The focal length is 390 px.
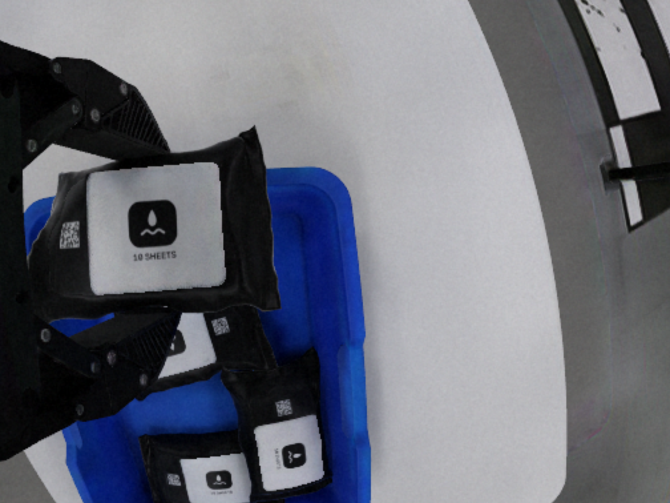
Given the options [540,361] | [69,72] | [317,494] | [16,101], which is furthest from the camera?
[540,361]

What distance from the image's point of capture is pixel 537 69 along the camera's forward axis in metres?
1.185

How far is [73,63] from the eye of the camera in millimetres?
93

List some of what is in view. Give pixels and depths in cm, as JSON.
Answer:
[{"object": "black packet", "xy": [196, 258], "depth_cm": 16.0}]

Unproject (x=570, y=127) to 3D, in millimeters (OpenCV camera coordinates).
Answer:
(891, -453, 1224)

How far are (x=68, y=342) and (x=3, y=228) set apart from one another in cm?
4.6

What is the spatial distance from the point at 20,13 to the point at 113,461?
455 millimetres

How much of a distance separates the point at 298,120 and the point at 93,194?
20.2 cm

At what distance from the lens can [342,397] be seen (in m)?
0.266

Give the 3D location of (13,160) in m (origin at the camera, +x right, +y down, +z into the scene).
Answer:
(-0.066, -0.019, 0.060)

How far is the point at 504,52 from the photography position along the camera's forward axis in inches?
45.51

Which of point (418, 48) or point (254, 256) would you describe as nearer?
point (254, 256)

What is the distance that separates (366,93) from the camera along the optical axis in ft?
1.060

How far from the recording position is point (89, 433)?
25.2 centimetres

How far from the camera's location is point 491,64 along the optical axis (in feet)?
1.127

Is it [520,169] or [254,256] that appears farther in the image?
[520,169]

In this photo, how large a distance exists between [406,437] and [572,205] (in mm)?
1245

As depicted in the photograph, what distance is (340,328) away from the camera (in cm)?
26.5
